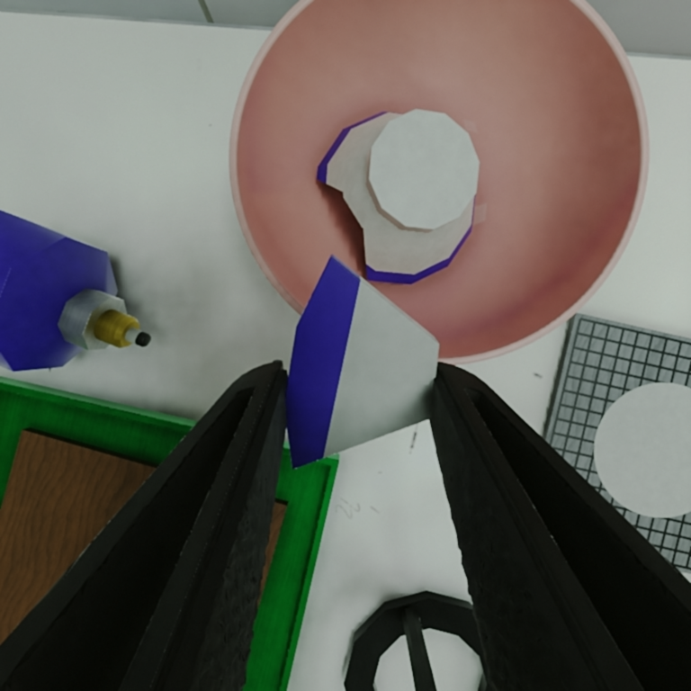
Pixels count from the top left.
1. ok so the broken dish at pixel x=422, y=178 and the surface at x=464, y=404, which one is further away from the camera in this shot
The broken dish at pixel x=422, y=178
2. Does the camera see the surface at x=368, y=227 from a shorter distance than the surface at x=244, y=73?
Yes
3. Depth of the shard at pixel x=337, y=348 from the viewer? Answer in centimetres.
7 cm
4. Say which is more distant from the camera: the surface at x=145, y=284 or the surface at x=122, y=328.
The surface at x=145, y=284
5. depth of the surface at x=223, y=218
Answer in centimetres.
20 cm
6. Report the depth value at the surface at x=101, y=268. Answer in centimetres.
18 cm
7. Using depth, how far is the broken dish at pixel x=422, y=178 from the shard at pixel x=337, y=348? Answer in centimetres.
10 cm
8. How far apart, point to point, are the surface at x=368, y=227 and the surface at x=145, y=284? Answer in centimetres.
13 cm
